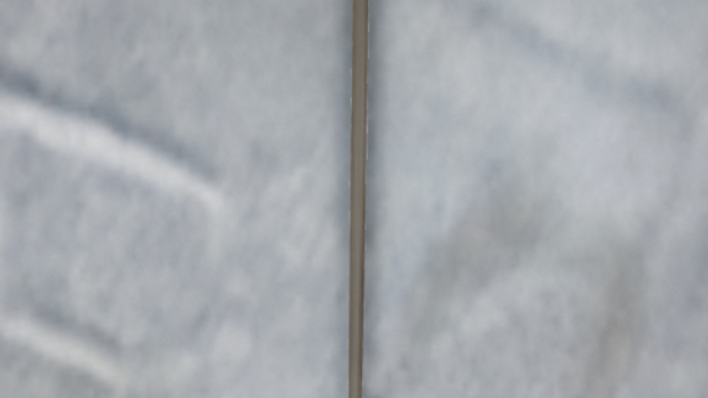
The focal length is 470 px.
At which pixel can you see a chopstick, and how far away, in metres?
(355, 114), 0.164 metres

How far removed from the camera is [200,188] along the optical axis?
0.557 ft

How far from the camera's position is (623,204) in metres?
0.163

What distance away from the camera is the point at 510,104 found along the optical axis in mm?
168

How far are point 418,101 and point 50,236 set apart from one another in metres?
0.137

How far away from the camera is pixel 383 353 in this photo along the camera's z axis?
6.31 inches

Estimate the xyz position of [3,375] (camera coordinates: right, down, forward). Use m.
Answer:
(-0.122, 0.062, 0.165)

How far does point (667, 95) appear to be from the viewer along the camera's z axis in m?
0.166

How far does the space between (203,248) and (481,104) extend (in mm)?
110

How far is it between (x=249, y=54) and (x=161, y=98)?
0.035 m

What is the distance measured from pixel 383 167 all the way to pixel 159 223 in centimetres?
8.1

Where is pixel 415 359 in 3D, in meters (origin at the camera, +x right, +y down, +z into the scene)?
(0.022, 0.056, 0.160)

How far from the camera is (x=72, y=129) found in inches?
6.85

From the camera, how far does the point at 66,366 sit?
0.164 meters

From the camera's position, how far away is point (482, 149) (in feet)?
0.548

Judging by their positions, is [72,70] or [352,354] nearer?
[352,354]
